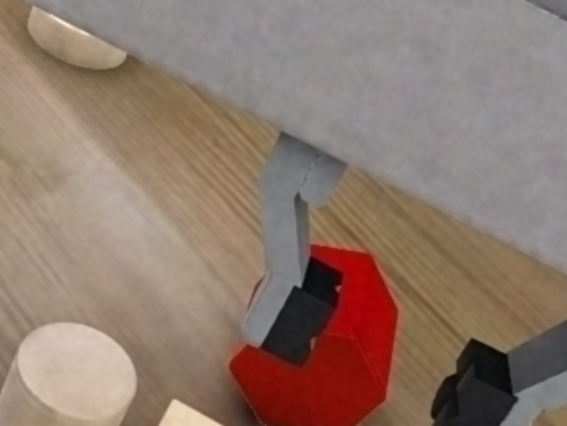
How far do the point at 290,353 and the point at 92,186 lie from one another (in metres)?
0.151

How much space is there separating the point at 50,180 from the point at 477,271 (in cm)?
16.5

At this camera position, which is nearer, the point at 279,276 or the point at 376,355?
the point at 279,276

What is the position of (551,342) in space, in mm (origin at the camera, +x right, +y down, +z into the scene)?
(54, 26, 217)

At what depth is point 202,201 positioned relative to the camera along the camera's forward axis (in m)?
0.363

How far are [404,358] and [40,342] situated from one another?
14.0cm

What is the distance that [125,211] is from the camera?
341 mm

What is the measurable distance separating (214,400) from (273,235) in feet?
0.343

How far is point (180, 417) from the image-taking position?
246mm

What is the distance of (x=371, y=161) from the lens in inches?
7.36

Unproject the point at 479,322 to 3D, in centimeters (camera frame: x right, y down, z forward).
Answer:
(6.9, 3.9, 37.7)

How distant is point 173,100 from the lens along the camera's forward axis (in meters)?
0.405

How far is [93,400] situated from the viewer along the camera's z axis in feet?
0.775

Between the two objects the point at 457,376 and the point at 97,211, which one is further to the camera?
the point at 97,211

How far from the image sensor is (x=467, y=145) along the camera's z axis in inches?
7.20

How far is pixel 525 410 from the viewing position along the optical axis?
20.9 centimetres
